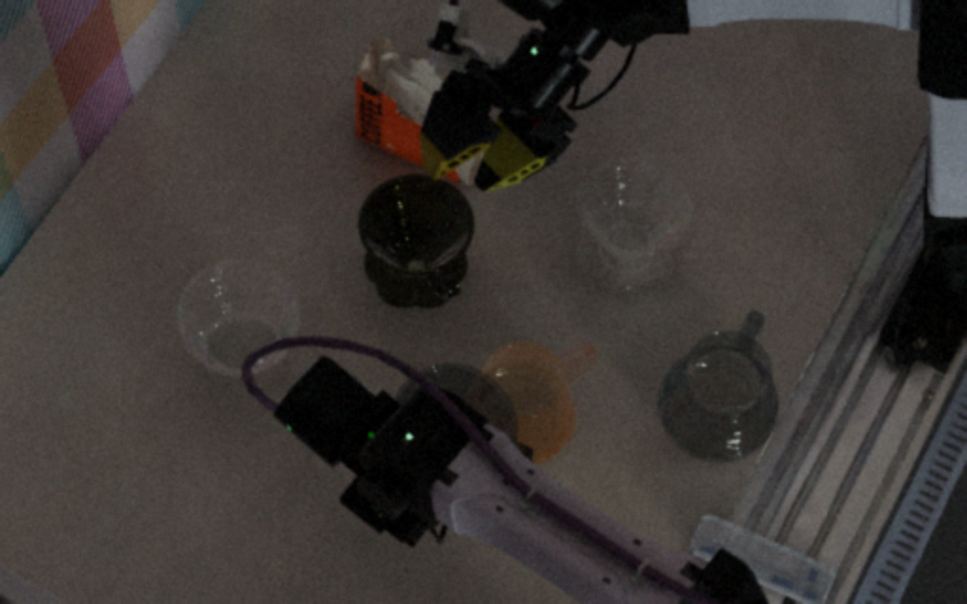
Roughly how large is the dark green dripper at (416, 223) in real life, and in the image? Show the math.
Actual size ≈ 12.3 cm
Opposite edges: (416, 173), (416, 305)
Size in pixels = 305 - 173 = 132 px
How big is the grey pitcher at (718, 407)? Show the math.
Actual size ≈ 11.7 cm
Opposite edges: (706, 336), (728, 462)
Size in pixels = √((728 - 706)² + (462 - 336)²) = 128 px
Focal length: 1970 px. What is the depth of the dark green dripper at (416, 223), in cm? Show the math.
Depth = focal length × actual size / size in pixels = 1970 × 12.3 / 132 = 183.6 cm
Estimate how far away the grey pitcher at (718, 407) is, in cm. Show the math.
Depth = focal length × actual size / size in pixels = 1970 × 11.7 / 128 = 180.1 cm
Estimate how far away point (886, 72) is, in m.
1.998
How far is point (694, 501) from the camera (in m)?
1.767
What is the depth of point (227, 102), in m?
1.952
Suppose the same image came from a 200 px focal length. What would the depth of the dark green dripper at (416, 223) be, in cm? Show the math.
Depth = focal length × actual size / size in pixels = 200 × 12.3 / 132 = 18.6 cm
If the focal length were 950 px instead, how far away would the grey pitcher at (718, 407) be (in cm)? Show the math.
Depth = focal length × actual size / size in pixels = 950 × 11.7 / 128 = 86.8 cm
